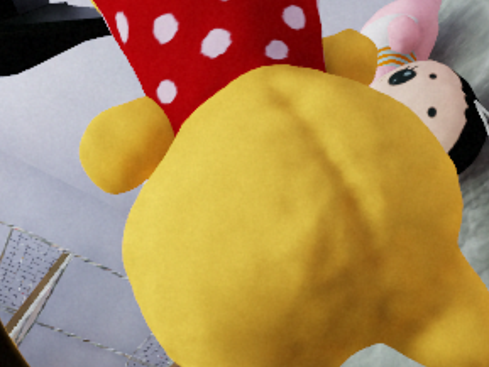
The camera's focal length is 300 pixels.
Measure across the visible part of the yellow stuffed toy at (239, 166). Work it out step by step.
True size ≈ 8.6 cm
Opposite edges: (135, 200), (412, 111)
Apparent size = √((412 − 135)² + (200 − 111)²) = 291 px
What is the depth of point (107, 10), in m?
0.106
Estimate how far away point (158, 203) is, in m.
0.084
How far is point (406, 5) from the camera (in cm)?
34.3
